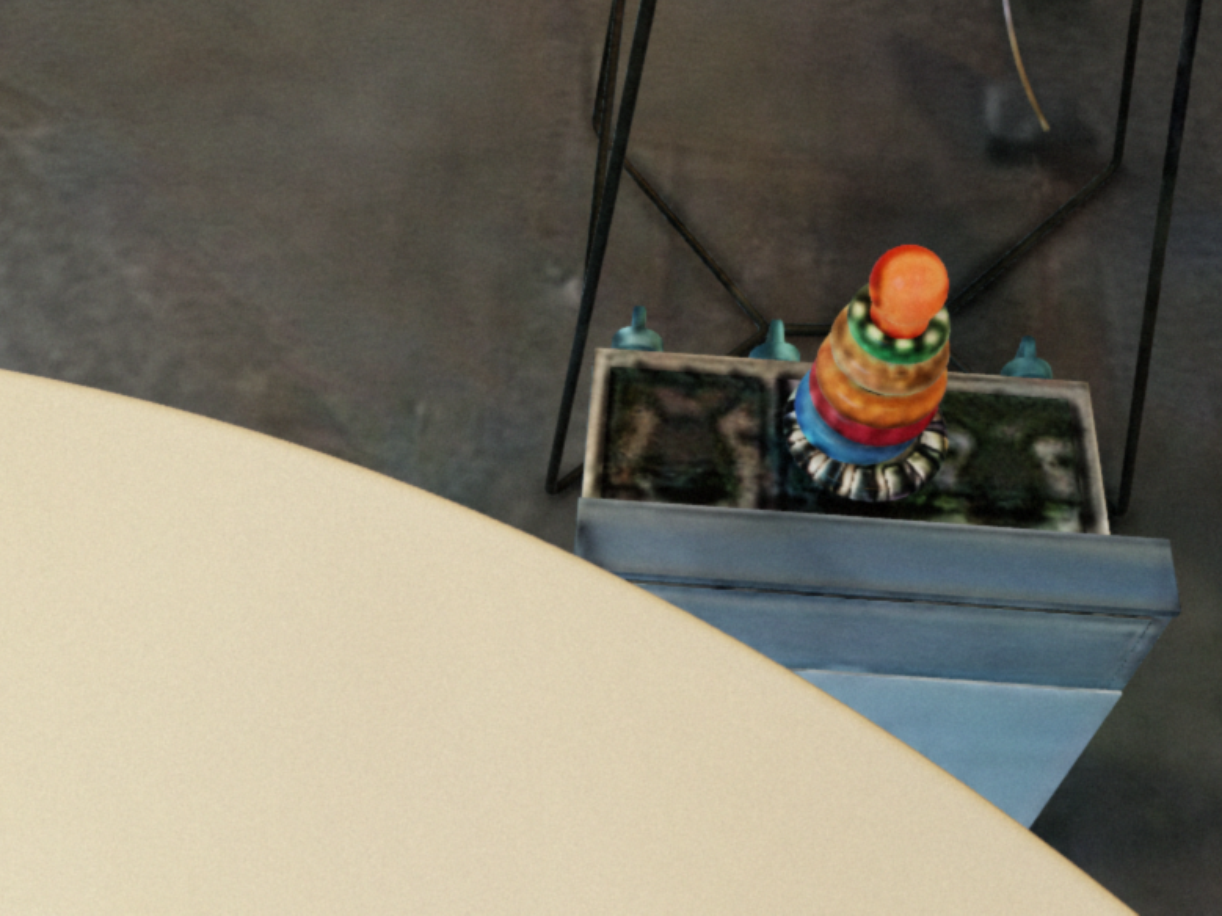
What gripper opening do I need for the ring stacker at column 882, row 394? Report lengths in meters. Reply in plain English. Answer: A grasp on the ring stacker at column 882, row 394 requires a jaw opening of about 0.093 meters.
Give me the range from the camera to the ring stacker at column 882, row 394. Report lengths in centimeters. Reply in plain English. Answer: From the lens, the ring stacker at column 882, row 394 is about 109.3 centimeters away.
